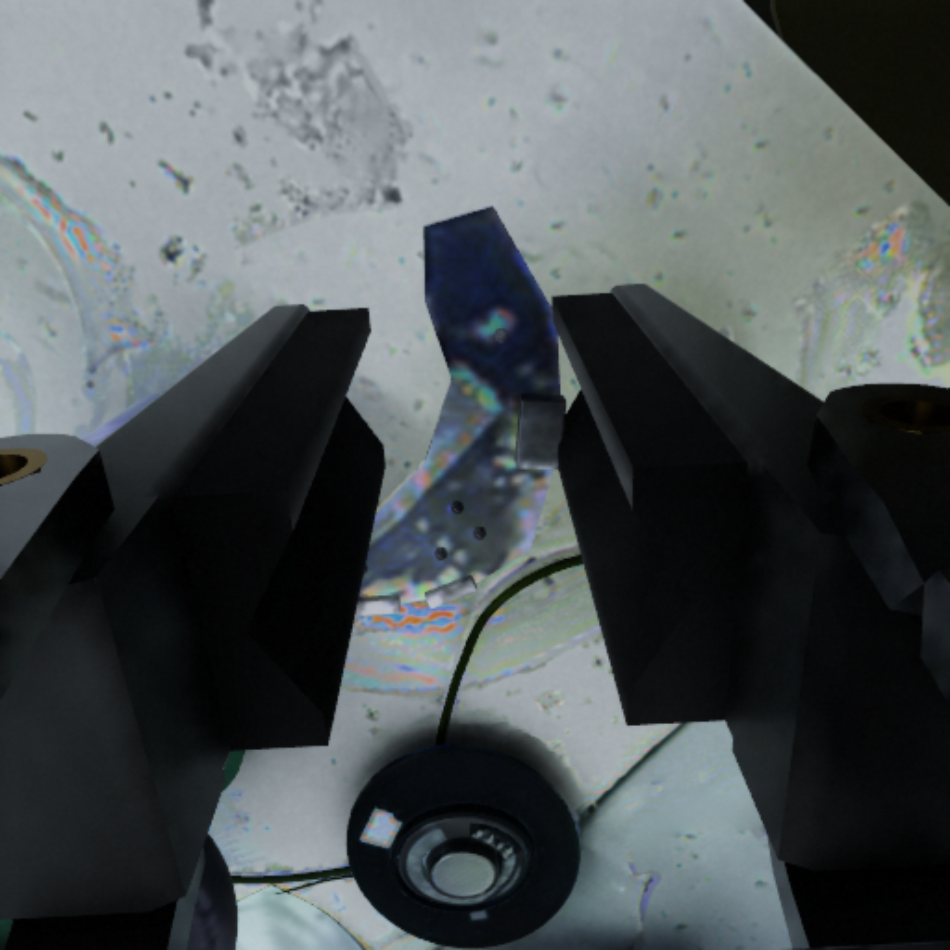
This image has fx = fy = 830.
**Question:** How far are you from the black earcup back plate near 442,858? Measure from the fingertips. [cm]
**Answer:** Around 19.8 cm to the black earcup back plate.

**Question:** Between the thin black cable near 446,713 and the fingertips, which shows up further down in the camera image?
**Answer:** The thin black cable near 446,713 is further down in the camera image.

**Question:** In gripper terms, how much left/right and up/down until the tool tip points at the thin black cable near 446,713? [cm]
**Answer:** 0.6 cm to the left and 13.7 cm down, roughly.

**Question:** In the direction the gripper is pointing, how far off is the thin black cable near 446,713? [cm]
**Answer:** It's 10.0 cm.

